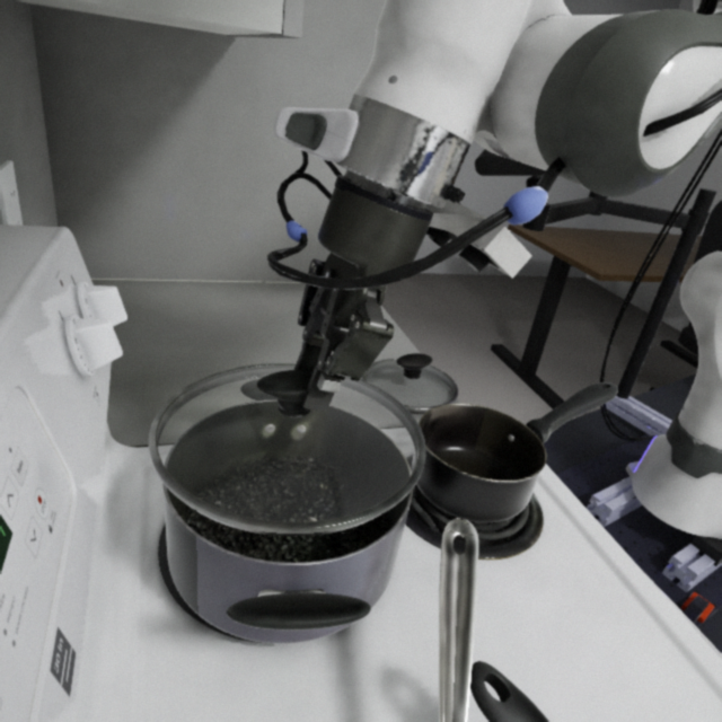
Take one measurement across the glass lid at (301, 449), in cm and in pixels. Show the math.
Actual span ~ 22.3 cm
Edges: (148, 449), (426, 449)
Span in the image = 426 - 148 = 278 px
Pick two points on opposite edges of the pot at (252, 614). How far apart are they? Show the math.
Actual span ~ 19.2 cm
Edges: (168, 562), (393, 568)
Span in the image = sqrt((393 - 168)**2 + (568 - 562)**2) = 225 px
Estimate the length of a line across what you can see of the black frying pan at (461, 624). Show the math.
Actual span ~ 2.6 cm
Edges: (439, 619), (474, 621)
Span in the image = sqrt((474 - 439)**2 + (621 - 619)**2) = 35 px
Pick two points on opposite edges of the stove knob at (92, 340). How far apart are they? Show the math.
Actual span ~ 3.7 cm
Edges: (70, 349), (114, 332)
Span in the image = sqrt((114 - 70)**2 + (349 - 332)**2) = 47 px
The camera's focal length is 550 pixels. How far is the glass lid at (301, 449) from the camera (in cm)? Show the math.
Distance = focal length * actual span / span in the image = 550 * 22.3 / 278 = 44.1 cm
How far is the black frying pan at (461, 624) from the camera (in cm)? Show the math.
Distance = focal length * actual span / span in the image = 550 * 2.6 / 35 = 40.9 cm
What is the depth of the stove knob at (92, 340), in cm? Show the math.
Distance = focal length * actual span / span in the image = 550 * 3.7 / 47 = 43.3 cm
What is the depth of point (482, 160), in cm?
83.8
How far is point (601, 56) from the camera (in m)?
0.296
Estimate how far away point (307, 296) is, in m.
0.467
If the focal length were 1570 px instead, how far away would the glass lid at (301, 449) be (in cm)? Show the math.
Distance = focal length * actual span / span in the image = 1570 * 22.3 / 278 = 125.9 cm
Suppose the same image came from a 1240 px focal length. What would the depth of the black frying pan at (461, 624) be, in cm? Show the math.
Distance = focal length * actual span / span in the image = 1240 * 2.6 / 35 = 92.1 cm
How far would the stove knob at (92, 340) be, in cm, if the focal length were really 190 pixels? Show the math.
Distance = focal length * actual span / span in the image = 190 * 3.7 / 47 = 15.0 cm
